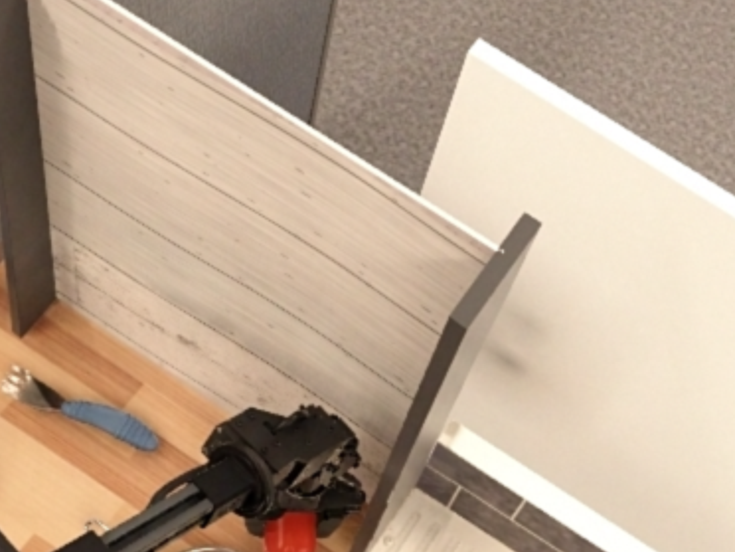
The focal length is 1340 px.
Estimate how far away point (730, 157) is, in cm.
215.7
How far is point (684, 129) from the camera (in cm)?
216.4
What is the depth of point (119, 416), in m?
1.08
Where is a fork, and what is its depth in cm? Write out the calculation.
Location: (143, 440)
Edges: (11, 381), (157, 443)
Apparent size = sqrt((157 - 11)^2 + (443 - 381)^2) = 159 px
Real size: about 13.1 cm
Depth = focal length * real size / apparent size = 1340 * 13.1 / 159 = 110.4 cm
